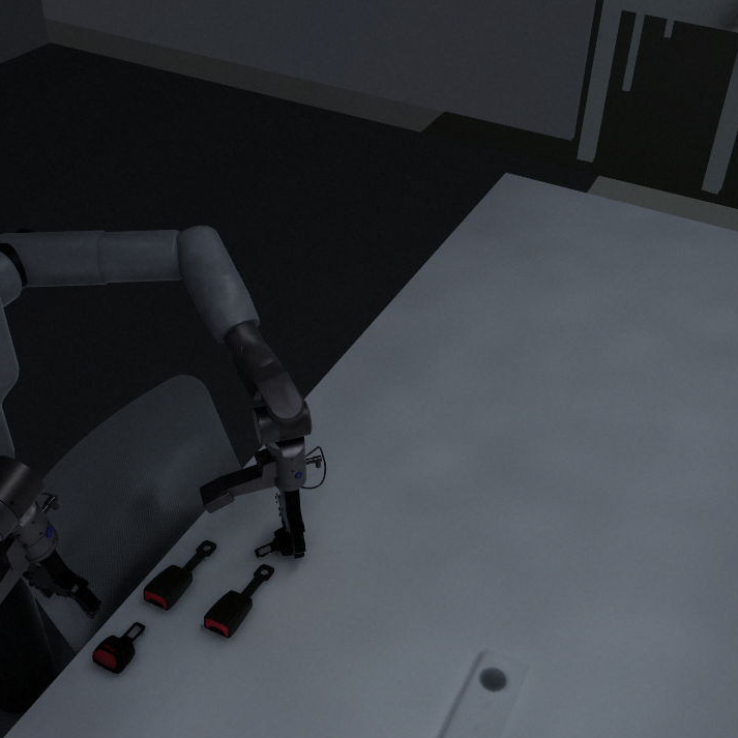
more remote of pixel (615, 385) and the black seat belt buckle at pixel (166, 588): Pixel (615, 385)
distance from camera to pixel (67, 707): 1.44m
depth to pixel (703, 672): 1.49m
